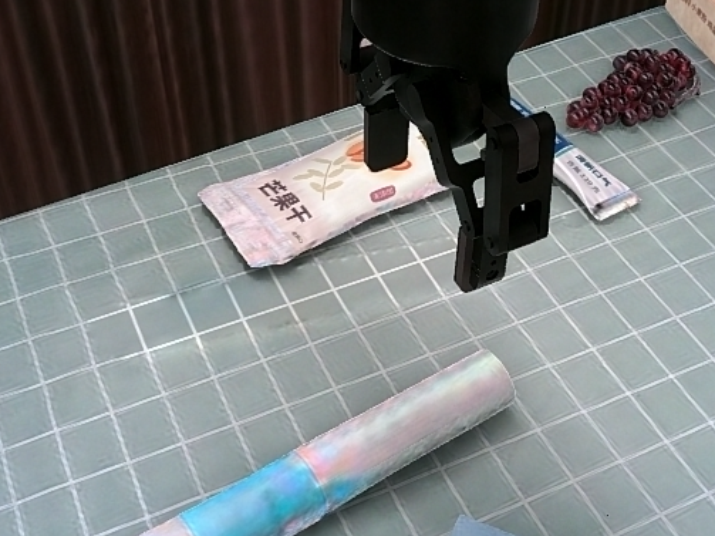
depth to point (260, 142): 0.966 metres
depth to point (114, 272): 0.850 metres
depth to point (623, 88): 0.980 metres
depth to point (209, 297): 0.828 metres
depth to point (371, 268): 0.849 metres
